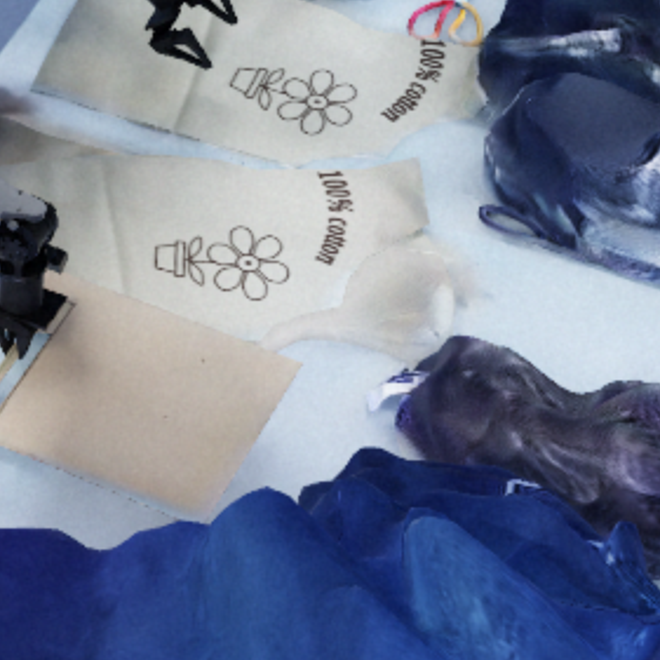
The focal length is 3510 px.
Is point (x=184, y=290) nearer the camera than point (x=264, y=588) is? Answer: No.
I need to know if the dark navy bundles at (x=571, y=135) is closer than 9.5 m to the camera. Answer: Yes.
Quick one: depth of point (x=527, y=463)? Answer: Approx. 4.40 m.
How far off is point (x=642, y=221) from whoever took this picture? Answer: Approx. 4.85 m.
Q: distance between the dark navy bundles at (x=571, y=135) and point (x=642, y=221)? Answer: Approx. 0.16 m.
